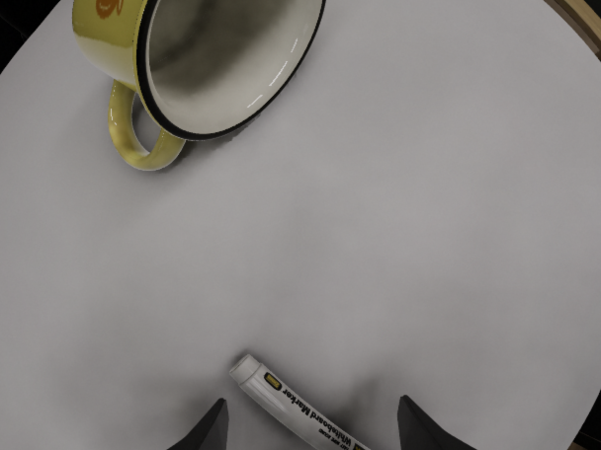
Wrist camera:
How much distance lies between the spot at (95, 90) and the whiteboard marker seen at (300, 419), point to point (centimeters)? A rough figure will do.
Approximately 23 cm.
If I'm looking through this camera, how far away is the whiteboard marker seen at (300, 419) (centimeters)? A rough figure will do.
Approximately 9 cm.
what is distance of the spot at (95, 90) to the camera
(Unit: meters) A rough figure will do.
Approximately 0.13 m.
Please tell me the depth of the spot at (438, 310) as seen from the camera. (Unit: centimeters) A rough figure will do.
Approximately 12 cm.
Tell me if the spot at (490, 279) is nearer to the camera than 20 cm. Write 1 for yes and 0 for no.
1
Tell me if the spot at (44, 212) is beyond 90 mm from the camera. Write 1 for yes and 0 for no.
1
